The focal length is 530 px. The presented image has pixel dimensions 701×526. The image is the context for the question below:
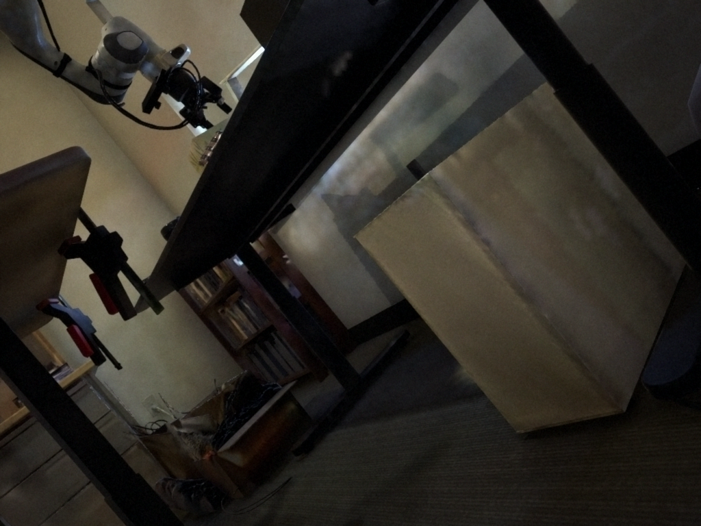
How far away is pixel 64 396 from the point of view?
2.660ft

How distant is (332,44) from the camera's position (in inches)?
33.11

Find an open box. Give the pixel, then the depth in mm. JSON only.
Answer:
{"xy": [259, 421], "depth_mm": 1878}

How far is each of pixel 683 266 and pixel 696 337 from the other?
0.311 m

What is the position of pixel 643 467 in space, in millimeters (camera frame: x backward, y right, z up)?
(-656, 364, -254)

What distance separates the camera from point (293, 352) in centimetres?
275.1

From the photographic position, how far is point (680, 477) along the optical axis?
60.5cm

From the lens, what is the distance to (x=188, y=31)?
2.366 m

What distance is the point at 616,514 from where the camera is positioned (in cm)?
62.3

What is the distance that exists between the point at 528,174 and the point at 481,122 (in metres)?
0.822

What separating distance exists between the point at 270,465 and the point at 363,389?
0.419m

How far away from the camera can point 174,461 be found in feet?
6.674

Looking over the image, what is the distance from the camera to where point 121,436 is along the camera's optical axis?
7.060ft

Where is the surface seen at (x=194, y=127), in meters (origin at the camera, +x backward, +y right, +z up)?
(-1.431, -0.422, 0.368)

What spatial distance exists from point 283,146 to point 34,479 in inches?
66.03

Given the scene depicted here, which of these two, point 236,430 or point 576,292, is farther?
point 236,430

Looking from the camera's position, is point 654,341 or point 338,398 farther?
point 338,398

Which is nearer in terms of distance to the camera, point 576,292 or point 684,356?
point 684,356
